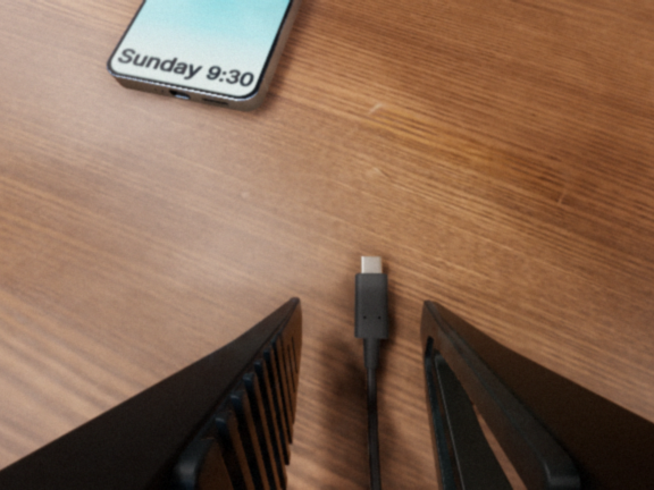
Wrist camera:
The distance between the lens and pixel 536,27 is 14 cm.
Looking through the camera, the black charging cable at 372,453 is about 9 cm away.
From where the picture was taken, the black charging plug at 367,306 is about 10 cm away.
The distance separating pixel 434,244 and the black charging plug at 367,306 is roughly 4 cm.
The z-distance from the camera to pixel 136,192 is 13 cm.
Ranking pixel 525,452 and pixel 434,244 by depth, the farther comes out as pixel 434,244.
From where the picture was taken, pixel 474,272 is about 11 cm away.
